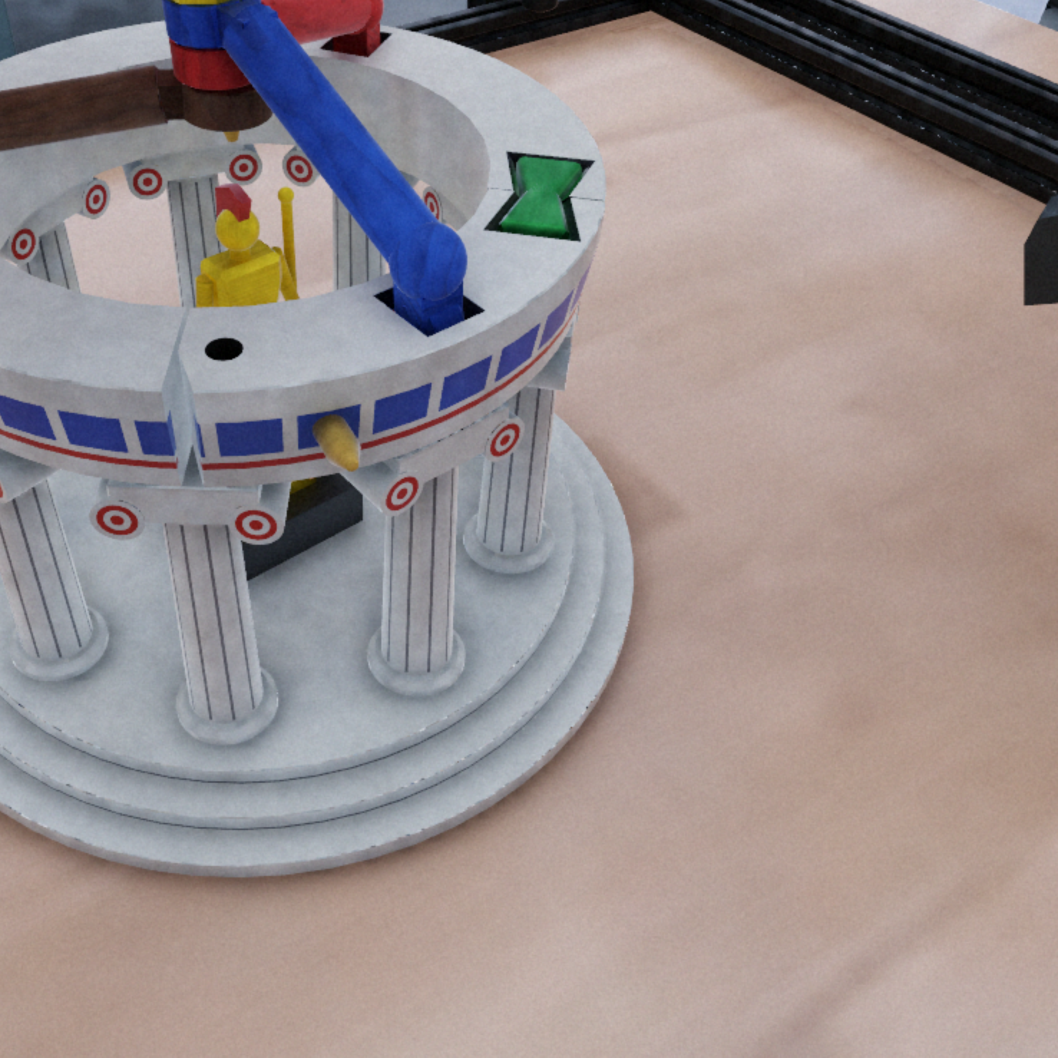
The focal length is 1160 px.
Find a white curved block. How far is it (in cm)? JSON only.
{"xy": [240, 389], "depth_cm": 22.1}
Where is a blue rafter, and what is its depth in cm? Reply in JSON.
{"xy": [422, 278], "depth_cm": 22.9}
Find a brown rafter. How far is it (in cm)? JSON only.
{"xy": [111, 96], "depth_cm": 26.7}
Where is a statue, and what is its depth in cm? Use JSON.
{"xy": [240, 228], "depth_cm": 29.5}
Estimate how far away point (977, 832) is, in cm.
30.8
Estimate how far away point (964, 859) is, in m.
0.302
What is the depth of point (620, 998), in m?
0.276
